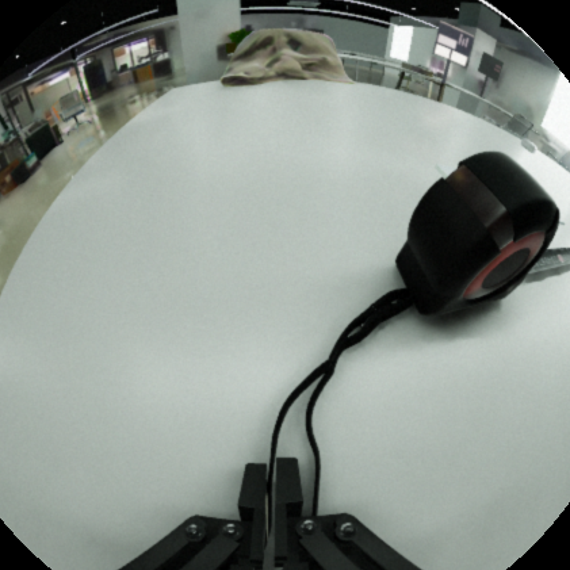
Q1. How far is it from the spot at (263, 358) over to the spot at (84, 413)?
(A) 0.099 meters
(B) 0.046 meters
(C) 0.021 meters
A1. A

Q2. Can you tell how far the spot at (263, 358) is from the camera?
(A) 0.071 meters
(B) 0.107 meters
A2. B

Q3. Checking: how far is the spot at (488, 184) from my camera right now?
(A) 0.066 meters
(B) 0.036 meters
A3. A

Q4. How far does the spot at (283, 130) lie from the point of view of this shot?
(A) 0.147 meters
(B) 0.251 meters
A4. B

